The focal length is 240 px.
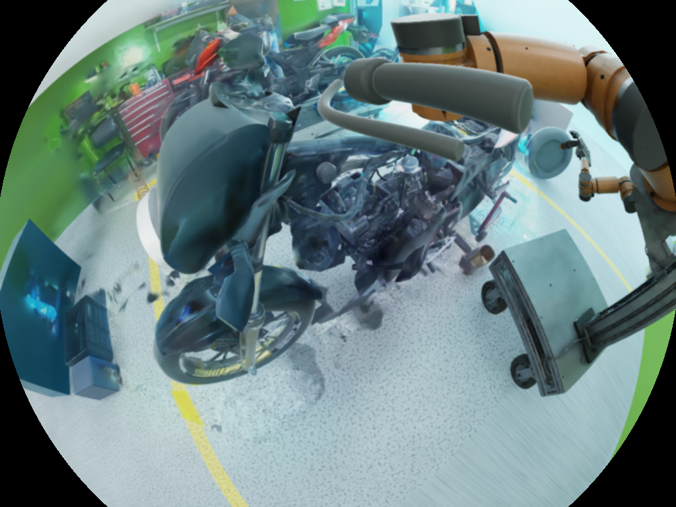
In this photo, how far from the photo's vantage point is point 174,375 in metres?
0.556

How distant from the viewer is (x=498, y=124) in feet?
0.295

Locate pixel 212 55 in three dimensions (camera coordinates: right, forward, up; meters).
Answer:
(-0.797, 0.973, 1.263)

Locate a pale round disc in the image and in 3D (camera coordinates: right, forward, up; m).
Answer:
[540, 161], at (1.886, 1.500, 0.856)

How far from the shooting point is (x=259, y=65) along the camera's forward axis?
11.25 inches

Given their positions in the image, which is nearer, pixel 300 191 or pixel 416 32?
pixel 416 32

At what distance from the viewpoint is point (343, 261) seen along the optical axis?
65.4cm

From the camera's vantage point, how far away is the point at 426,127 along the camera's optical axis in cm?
63.7

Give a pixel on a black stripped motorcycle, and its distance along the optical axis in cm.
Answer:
(179,228), 21.7 cm

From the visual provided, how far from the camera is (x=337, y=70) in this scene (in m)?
1.675

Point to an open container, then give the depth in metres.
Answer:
(469, 267), 1.087 metres

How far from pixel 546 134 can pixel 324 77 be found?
1.978m

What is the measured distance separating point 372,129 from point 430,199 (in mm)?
641

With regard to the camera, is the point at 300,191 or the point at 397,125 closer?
the point at 397,125

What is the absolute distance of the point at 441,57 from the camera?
0.203 m

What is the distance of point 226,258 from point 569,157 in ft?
8.727

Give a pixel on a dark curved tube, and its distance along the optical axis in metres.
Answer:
(333,217), 0.408 metres

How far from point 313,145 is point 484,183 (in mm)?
760

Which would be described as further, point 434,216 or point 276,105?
point 434,216

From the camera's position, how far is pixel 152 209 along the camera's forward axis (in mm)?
289

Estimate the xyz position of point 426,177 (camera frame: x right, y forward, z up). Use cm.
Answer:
(24.9, 60.8, 21.4)
